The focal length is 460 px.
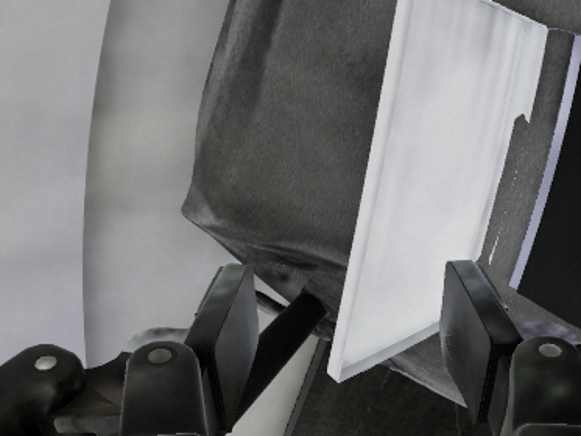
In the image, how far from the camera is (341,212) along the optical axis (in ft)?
1.00

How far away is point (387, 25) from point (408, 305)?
16.8 centimetres

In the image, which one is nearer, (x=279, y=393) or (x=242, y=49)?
(x=242, y=49)

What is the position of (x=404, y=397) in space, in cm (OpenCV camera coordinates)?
(31.3, 52.4, 121.9)

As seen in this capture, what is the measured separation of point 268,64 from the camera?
0.30m

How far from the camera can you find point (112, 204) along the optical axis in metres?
0.28

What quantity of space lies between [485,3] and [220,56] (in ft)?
0.60

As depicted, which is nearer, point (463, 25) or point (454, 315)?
point (454, 315)

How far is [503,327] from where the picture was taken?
75 millimetres

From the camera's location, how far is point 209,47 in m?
0.30

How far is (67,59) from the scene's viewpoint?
17.9 centimetres

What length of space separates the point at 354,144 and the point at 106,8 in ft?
0.56

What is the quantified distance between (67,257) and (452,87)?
0.714ft

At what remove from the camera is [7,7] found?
0.457ft

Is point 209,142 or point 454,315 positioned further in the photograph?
point 209,142

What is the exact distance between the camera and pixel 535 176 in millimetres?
241

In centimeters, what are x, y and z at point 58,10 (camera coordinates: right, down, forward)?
(-10.0, -8.3, 16.1)

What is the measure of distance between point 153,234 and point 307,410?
1241 mm

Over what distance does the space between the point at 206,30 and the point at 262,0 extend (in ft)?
0.14

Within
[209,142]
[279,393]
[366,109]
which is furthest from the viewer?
[279,393]

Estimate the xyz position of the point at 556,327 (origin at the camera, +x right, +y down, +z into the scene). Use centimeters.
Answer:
(5.1, 2.3, 7.7)

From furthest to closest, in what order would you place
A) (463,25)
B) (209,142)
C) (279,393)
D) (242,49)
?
(279,393) → (209,142) → (242,49) → (463,25)

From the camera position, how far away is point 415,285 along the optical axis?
23.9 cm
